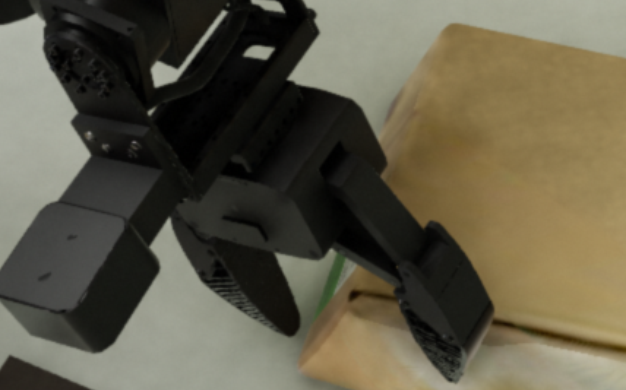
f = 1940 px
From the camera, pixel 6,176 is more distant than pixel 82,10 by 31 centimetres.
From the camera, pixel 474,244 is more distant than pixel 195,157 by 13 centimetres.
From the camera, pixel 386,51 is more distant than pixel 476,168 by 15 centimetres.
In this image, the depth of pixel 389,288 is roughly 89 centimetres.
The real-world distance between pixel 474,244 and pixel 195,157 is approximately 18 centimetres.
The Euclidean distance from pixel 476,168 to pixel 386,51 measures 17 centimetres.
